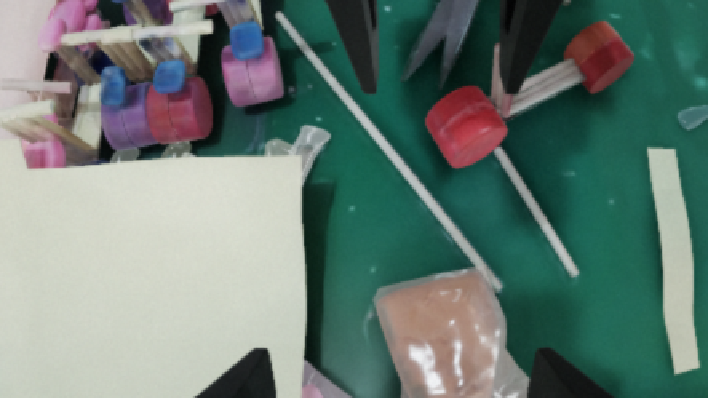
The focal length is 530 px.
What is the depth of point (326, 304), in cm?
23.7
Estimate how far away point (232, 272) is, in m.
0.219
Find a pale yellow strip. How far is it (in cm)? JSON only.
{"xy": [676, 232], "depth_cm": 23.5}
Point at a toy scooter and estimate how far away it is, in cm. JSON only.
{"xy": [165, 107], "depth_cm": 24.2}
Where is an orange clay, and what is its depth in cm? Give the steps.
Pixel: (438, 365)
Endpoints: (395, 367), (506, 340)
Size in the image = √((506 - 395)² + (367 - 340)²) = 114 px
Physical size ≈ 4.7 cm
Depth = focal length · physical size / size in the image = 530 · 4.7 / 114 = 21.9 cm
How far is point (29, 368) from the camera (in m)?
0.209
